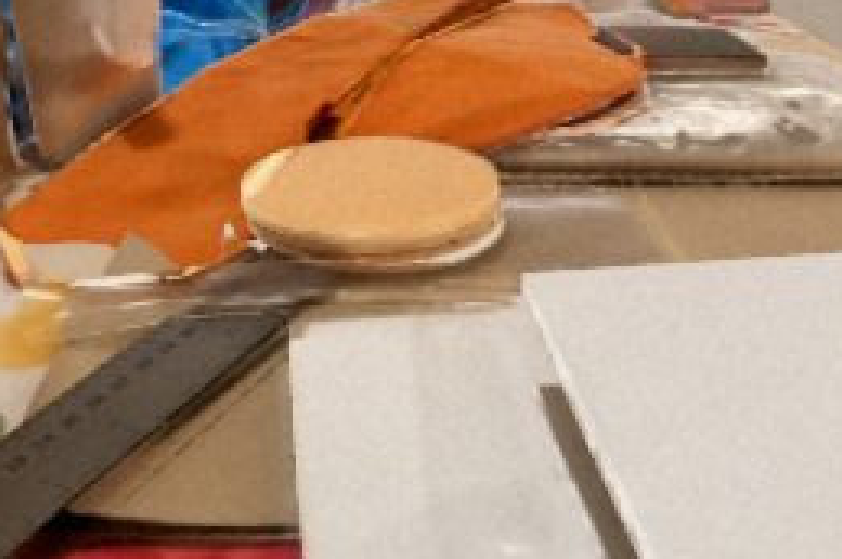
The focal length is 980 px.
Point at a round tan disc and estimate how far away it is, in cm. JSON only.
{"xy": [381, 177], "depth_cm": 34.0}
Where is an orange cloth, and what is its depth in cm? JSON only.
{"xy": [414, 73], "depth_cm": 43.6}
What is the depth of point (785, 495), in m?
0.150
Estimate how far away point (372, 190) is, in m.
0.328
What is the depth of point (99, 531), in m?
0.202
